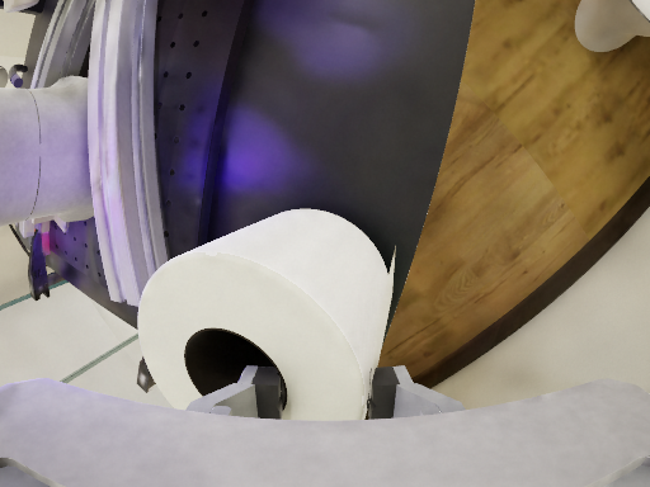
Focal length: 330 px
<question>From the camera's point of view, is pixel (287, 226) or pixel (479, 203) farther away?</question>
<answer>Pixel (479, 203).</answer>
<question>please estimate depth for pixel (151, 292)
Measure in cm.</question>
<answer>11.9 centimeters.</answer>
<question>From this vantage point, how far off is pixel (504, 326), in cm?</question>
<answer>84.5 centimeters.</answer>
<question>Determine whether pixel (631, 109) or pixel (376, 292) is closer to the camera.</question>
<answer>Pixel (376, 292).</answer>
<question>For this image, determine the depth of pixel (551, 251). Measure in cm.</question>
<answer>81.2 centimeters.</answer>
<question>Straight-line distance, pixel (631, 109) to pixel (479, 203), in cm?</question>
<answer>62.5 centimeters.</answer>
